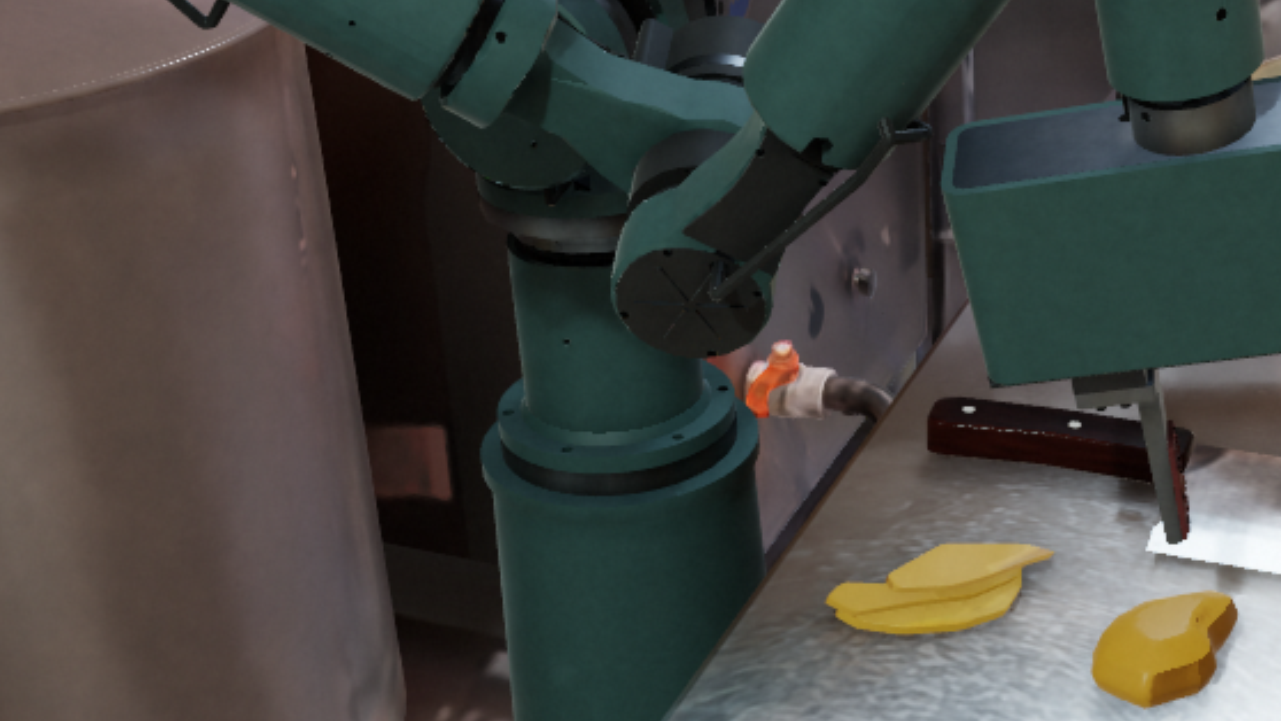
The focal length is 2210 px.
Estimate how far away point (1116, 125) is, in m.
0.682
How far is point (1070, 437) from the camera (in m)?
0.919
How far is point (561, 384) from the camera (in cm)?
119.8
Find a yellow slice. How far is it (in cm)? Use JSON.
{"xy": [956, 572], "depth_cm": 84.3}
